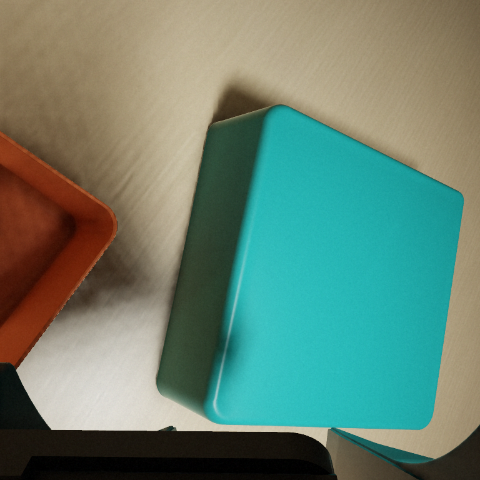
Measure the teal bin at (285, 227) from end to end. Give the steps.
Physical size ≈ 17.8 cm
Endpoints: (288, 426), (348, 136)
Apparent size = √((348 - 288)² + (426 - 136)²) = 296 px
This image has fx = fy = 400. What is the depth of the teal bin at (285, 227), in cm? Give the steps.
Distance from the camera = focal length · physical size / apparent size = 400 · 17.8 / 296 = 24.1 cm
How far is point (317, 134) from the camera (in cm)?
23.8
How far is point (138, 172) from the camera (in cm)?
25.5
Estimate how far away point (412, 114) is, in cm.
38.2
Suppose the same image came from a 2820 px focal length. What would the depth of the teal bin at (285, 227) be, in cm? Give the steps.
Distance from the camera = focal length · physical size / apparent size = 2820 · 17.8 / 296 = 169.6 cm
